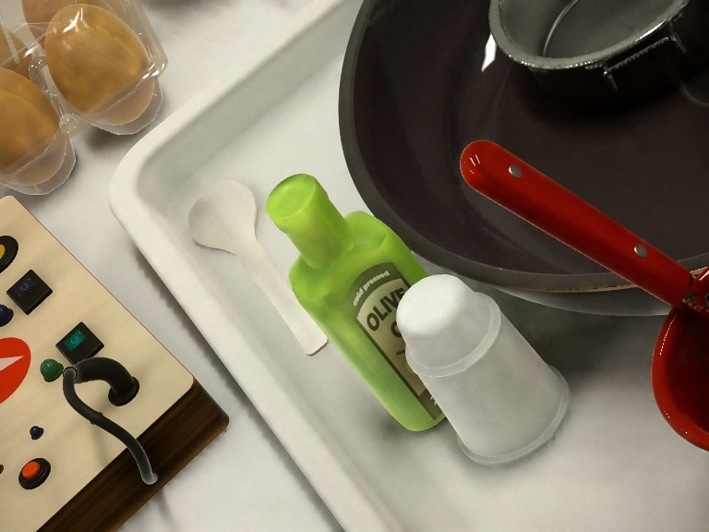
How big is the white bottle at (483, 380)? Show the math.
Actual span: about 7.9 cm
Edges: (404, 295), (543, 446)
Span in the image = sqrt((543 - 404)^2 + (446 - 295)^2) = 205 px
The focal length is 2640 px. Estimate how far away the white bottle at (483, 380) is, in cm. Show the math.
Depth = focal length * actual span / span in the image = 2640 * 7.9 / 205 = 101.7 cm
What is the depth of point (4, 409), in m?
1.100
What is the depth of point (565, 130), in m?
1.065
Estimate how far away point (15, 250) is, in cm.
116.6
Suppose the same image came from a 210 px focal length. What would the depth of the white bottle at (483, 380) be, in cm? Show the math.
Depth = focal length * actual span / span in the image = 210 * 7.9 / 205 = 8.1 cm
